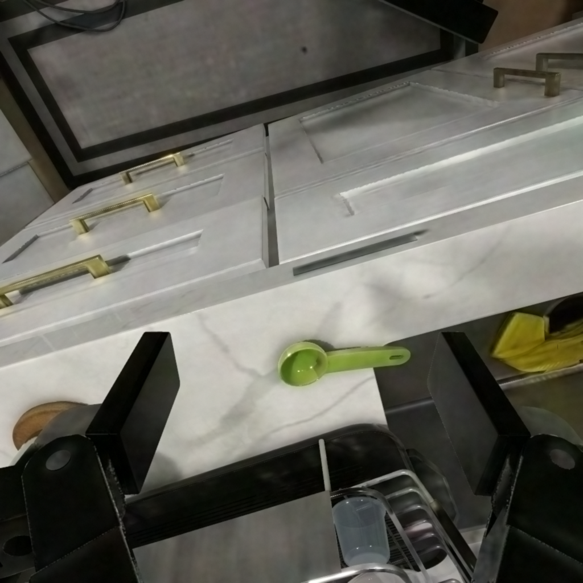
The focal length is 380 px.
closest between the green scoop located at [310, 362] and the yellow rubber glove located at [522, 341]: the green scoop
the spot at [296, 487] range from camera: 42 cm
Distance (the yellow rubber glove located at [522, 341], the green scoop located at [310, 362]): 49 cm
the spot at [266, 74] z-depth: 103 cm
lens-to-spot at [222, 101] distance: 105 cm
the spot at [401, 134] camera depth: 59 cm
